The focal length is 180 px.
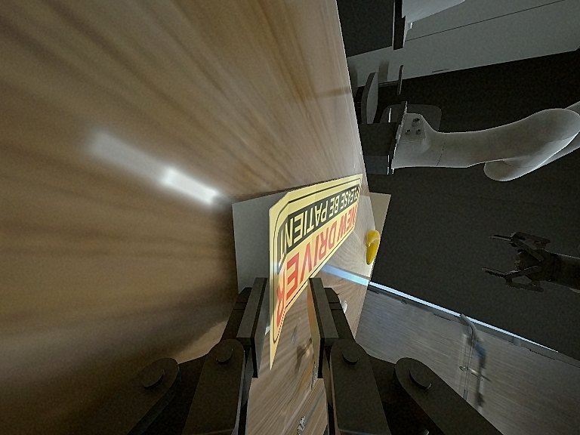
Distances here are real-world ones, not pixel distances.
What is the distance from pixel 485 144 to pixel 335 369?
0.777 meters

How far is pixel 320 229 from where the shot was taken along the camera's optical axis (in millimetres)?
179

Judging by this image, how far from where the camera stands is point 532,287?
44.4 cm

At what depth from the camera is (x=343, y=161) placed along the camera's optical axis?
0.214 meters

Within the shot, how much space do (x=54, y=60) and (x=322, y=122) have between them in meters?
0.141

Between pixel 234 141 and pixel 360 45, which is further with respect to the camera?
pixel 360 45

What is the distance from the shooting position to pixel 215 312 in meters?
0.089

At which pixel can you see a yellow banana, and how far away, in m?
(371, 236), 0.504 m

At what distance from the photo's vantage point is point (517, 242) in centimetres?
47.7

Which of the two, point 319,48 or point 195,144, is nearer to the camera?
point 195,144

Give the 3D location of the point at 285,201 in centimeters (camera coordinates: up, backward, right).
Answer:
(0.9, -10.3, -0.3)

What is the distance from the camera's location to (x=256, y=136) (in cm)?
8.9

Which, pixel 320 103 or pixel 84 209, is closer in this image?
pixel 84 209

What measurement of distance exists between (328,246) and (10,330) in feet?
0.667

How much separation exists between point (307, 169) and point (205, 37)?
9.4 centimetres

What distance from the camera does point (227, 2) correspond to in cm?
6.5

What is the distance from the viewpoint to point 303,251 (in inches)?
5.96

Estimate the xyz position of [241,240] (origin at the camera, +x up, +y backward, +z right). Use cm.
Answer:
(-1.2, -9.0, -2.5)
